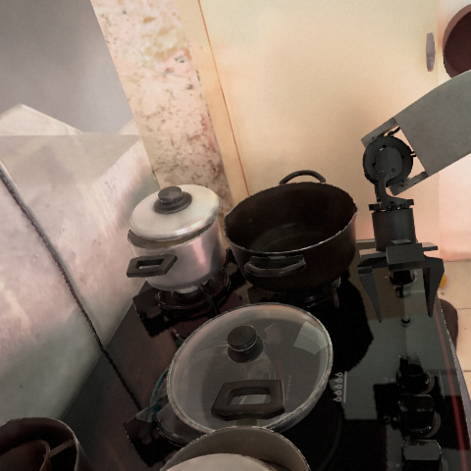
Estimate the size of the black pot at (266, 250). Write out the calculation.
Physical span: about 23.2 cm
Endpoints: (237, 264), (356, 205)
Span in the image = sqrt((356 - 237)^2 + (264 - 205)^2) = 133 px
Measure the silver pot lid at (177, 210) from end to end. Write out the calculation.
Physical span: about 16.5 cm
Endpoints: (134, 233), (215, 192)
Span in the image = sqrt((215 - 134)^2 + (233 - 192)^2) = 91 px
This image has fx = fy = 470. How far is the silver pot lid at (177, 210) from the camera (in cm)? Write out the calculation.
Depth = focal length * physical span / span in the image = 470 * 16.5 / 91 = 85.2 cm
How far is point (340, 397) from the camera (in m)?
0.670
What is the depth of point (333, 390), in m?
0.684
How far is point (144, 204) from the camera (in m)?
0.882
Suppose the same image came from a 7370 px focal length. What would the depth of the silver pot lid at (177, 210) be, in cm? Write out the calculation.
Depth = focal length * physical span / span in the image = 7370 * 16.5 / 91 = 1336.3 cm
